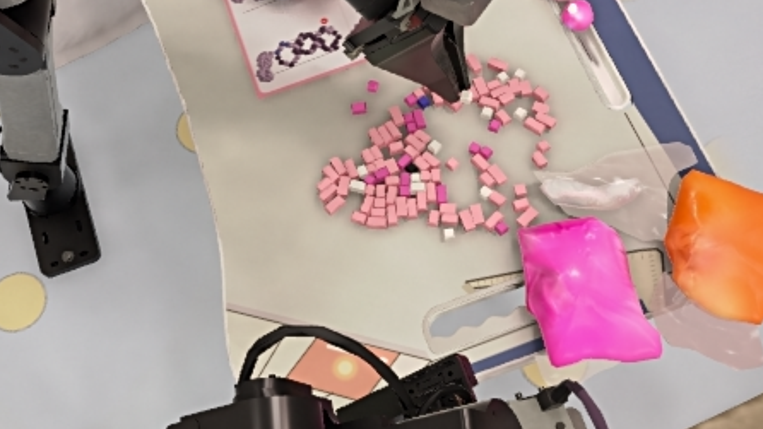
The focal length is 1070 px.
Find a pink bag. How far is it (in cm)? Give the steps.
Position in the image: (587, 322)
Edge pixels: (556, 222), (604, 369)
Apparent span = sqrt((604 - 556)^2 + (369 - 222)^2) = 155 px
Real span: about 11.8 cm
Depth = focal length * real span / apparent span = 1070 * 11.8 / 155 = 81.5 cm
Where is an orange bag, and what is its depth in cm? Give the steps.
Position in the image: (719, 317)
Edge pixels: (701, 353), (744, 186)
Apparent span = sqrt((744 - 701)^2 + (353 - 186)^2) = 172 px
Real span: about 13.5 cm
Depth = focal length * real span / apparent span = 1070 * 13.5 / 172 = 84.0 cm
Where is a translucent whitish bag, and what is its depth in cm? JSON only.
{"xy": [632, 197], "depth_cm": 83.1}
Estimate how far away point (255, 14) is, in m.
0.967
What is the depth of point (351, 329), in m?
0.837
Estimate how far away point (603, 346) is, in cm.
78.2
